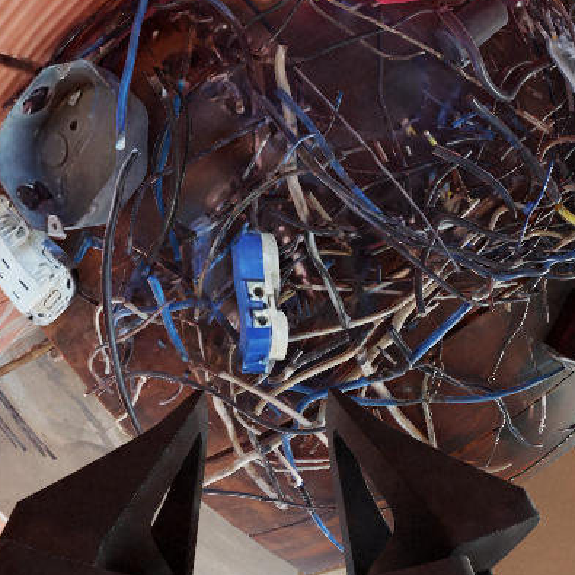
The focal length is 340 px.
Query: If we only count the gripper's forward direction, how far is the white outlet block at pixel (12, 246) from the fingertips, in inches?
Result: About 3.5 in
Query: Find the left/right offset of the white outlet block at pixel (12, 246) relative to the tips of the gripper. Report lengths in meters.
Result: 0.161 m to the left
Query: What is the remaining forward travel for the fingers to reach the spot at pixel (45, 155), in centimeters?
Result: About 11.8 cm
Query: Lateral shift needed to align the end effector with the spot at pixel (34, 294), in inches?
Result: 5.9 in to the left
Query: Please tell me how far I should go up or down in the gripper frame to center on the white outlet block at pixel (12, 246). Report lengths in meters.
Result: 0.036 m up
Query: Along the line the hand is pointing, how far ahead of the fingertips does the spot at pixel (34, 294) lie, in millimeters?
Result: About 88 mm
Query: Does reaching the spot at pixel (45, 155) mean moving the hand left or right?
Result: Left
